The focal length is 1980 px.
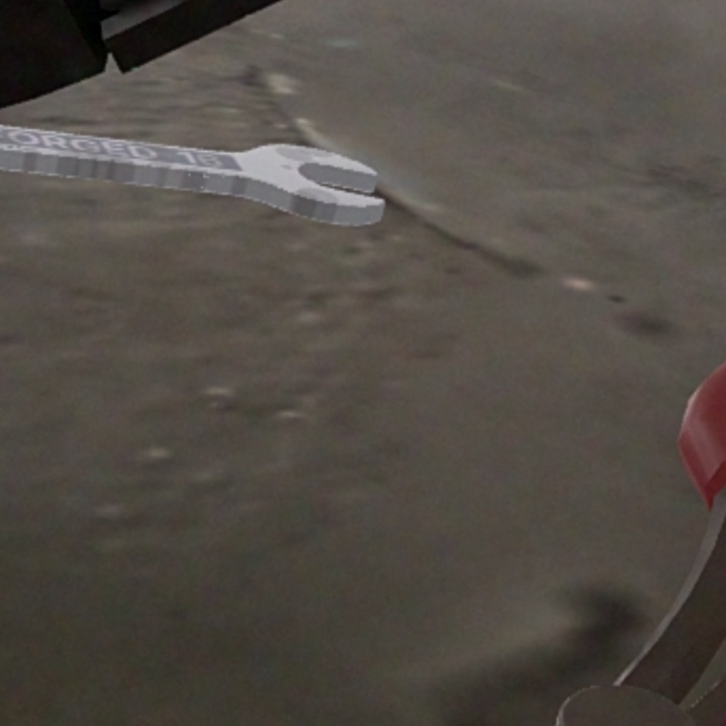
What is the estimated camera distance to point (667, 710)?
0.285 meters

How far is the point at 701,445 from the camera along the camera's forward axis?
14.03 inches

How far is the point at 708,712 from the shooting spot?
287 mm

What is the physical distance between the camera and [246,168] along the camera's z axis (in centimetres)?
45.5

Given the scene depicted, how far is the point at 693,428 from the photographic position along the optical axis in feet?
1.184

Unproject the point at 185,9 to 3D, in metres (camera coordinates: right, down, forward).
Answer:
(-0.032, -0.064, 0.360)

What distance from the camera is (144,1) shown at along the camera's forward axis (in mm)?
367

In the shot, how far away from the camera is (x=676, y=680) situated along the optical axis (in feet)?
0.968

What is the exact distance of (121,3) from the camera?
0.371 m

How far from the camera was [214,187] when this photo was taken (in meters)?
0.449
